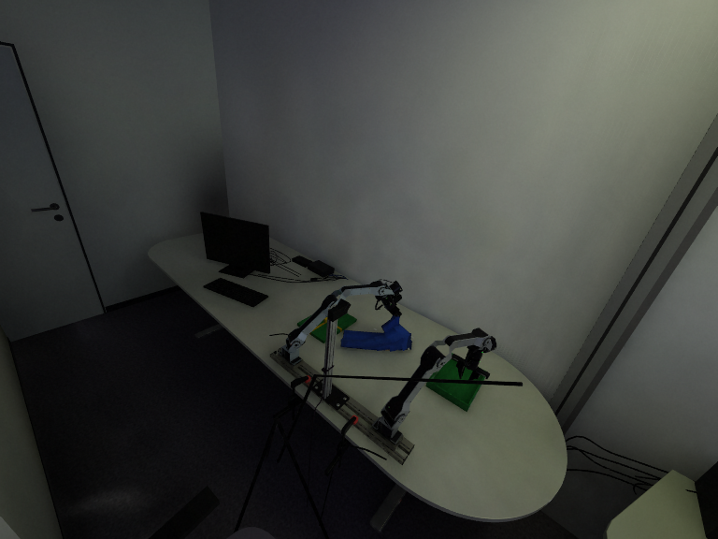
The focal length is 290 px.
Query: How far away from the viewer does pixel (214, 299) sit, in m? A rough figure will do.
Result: 1.9m
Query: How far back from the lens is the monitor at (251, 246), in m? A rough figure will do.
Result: 2.1m
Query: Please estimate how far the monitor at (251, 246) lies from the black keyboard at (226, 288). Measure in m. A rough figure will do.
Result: 0.3m
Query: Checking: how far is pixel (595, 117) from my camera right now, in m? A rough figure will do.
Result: 1.2m
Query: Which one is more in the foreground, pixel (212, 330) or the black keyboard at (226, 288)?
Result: The black keyboard at (226, 288)
